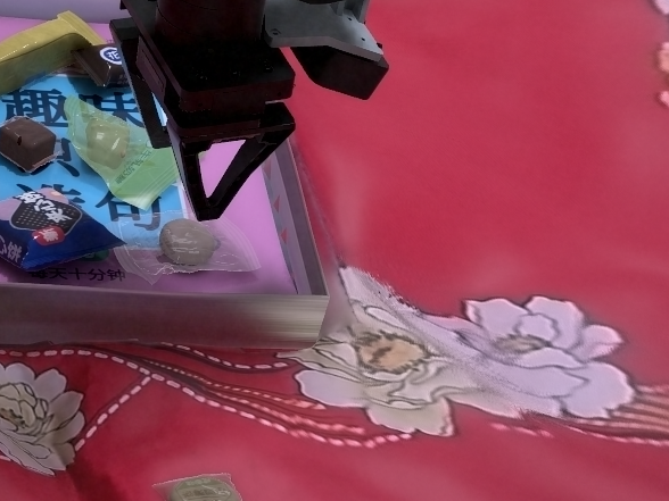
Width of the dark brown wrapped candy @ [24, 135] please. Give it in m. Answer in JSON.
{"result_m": 0.03}
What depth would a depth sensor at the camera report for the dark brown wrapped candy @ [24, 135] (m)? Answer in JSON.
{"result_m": 1.83}
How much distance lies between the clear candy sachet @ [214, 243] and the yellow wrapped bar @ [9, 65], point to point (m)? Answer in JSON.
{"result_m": 0.19}
